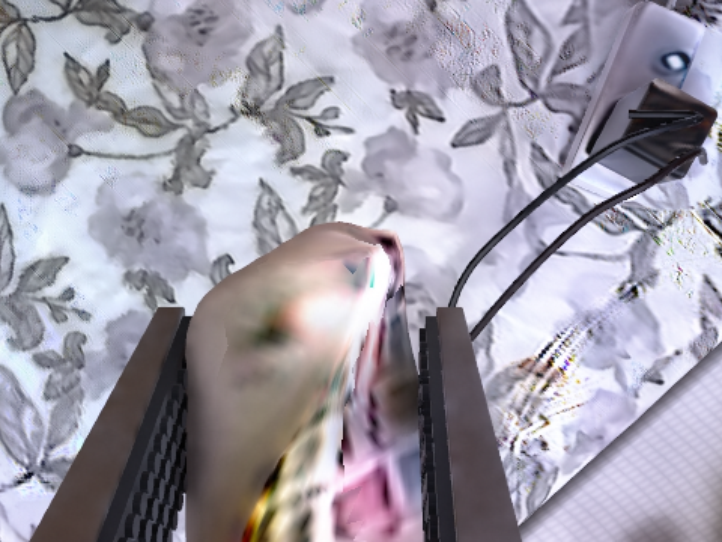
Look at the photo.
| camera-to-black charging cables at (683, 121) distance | 43.9 cm |
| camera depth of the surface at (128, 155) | 56.0 cm |
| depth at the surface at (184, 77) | 55.8 cm |
